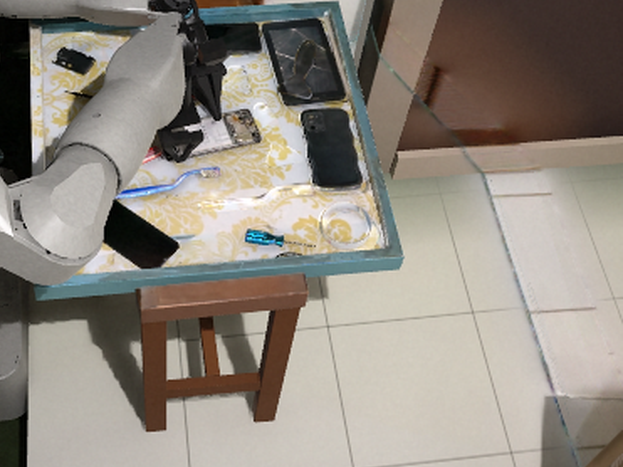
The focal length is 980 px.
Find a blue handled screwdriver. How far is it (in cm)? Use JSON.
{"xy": [256, 236], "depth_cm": 150.8}
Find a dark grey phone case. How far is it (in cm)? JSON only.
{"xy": [333, 135], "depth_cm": 163.4}
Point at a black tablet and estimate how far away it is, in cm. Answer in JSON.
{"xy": [323, 83], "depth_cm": 169.9}
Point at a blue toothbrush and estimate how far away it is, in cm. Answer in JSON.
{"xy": [155, 190], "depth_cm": 156.3}
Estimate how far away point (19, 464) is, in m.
1.961
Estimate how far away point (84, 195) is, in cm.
111.5
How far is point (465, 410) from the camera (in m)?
1.892
